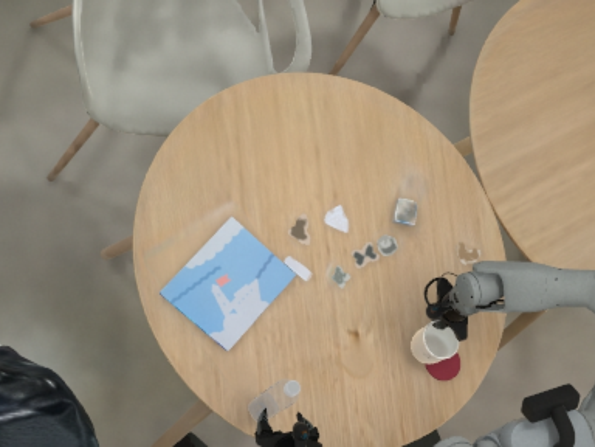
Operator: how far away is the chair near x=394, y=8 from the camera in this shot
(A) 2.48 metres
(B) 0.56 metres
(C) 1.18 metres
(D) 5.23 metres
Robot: (D) 5.23 metres
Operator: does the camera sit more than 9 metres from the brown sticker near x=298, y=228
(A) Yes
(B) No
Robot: (B) No
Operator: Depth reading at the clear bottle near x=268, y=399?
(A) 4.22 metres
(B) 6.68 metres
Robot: (A) 4.22 metres
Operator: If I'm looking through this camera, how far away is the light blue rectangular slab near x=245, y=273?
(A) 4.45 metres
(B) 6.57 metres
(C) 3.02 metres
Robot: (A) 4.45 metres
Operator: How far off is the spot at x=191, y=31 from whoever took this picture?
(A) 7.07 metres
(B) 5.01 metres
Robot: (B) 5.01 metres
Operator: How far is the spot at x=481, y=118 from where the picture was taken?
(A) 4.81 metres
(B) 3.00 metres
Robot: (A) 4.81 metres
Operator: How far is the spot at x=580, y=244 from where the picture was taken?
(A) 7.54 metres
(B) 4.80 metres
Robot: (B) 4.80 metres
